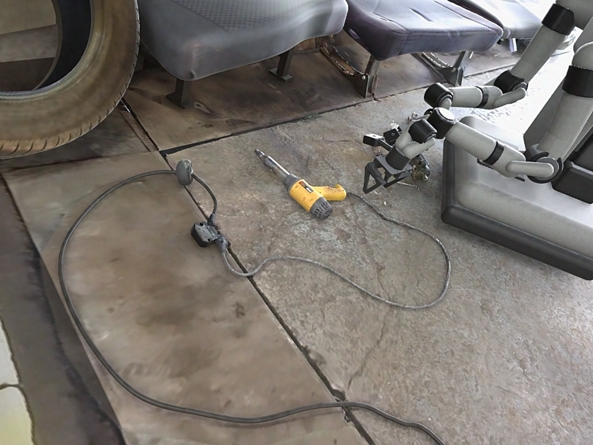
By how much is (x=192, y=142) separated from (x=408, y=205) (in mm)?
689

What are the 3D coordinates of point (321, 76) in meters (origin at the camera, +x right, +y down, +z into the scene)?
(0.099, -0.585, 1.978)

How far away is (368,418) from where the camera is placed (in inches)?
38.75

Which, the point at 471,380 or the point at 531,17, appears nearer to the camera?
the point at 471,380

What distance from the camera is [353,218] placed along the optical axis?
4.658 feet

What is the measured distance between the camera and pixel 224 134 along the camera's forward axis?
153.4 cm

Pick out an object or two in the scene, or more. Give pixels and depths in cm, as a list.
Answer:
- black plug [198,230]: 115.6 cm
- purple-grey car seat [417,23]: 191.9 cm
- dark grey rounded cylinder [183,166]: 124.4 cm
- dark grey cable [60,270]: 98.4 cm
- yellow heat gun [311,204]: 134.3 cm
- grey power cord [366,292]: 122.0 cm

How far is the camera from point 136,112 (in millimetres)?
1460

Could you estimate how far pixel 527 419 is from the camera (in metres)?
1.093

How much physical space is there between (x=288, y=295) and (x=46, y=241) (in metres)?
0.538

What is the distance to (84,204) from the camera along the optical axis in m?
1.138

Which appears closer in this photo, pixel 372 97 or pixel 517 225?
pixel 517 225

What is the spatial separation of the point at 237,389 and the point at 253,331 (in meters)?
0.139

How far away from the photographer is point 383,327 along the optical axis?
1.162 m

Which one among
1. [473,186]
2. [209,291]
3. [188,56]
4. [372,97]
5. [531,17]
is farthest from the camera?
[531,17]

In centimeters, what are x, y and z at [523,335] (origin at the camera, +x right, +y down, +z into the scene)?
(58.7, 29.3, 127.7)

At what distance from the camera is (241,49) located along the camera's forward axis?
4.296ft

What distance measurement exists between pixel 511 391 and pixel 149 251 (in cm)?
88.7
